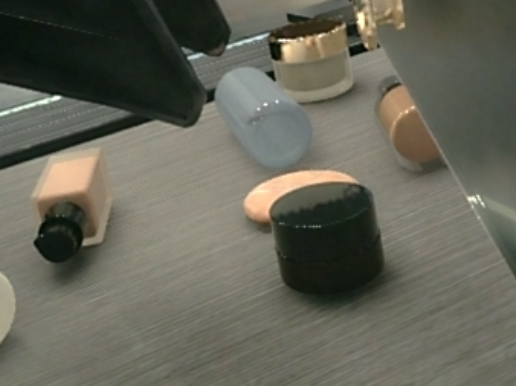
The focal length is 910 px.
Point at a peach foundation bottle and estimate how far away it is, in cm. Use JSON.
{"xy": [70, 170], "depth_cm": 49.4}
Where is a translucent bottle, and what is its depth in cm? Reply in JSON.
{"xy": [277, 122], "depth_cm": 51.7}
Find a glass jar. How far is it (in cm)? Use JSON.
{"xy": [312, 73], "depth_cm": 62.4}
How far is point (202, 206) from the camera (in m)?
0.495
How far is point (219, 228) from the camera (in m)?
0.464
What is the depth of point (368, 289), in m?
0.378
